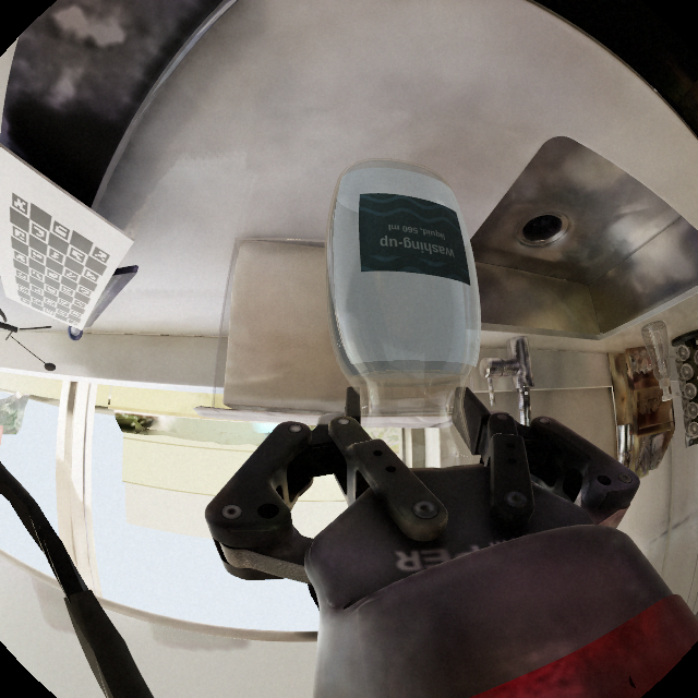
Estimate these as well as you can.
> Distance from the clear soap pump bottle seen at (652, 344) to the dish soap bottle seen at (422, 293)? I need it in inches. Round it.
approximately 30 in
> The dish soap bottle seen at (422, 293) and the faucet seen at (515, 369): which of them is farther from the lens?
the faucet
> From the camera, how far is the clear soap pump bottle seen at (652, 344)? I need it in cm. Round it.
approximately 49 cm
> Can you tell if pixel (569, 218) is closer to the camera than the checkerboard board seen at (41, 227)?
no
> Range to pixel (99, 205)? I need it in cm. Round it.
approximately 22 cm
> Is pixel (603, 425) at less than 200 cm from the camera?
yes
